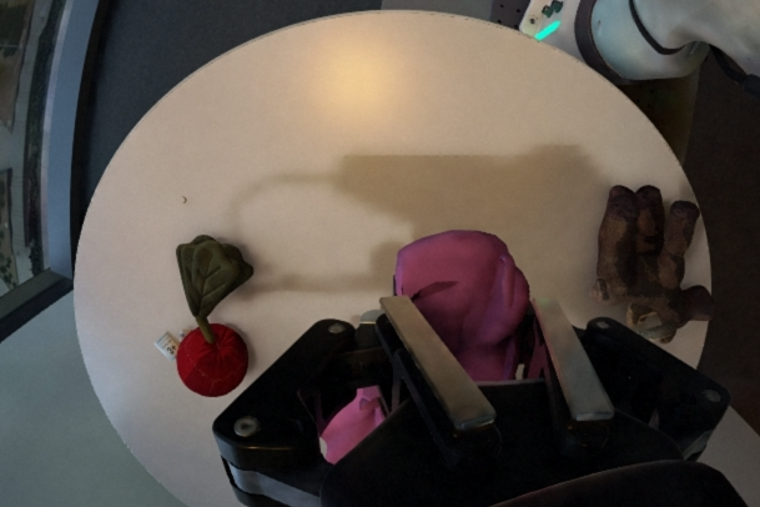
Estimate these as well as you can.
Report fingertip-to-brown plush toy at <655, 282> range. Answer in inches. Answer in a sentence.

Distance from the claw tips to the brown plush toy at <655, 282> is estimated at 11.7 in.

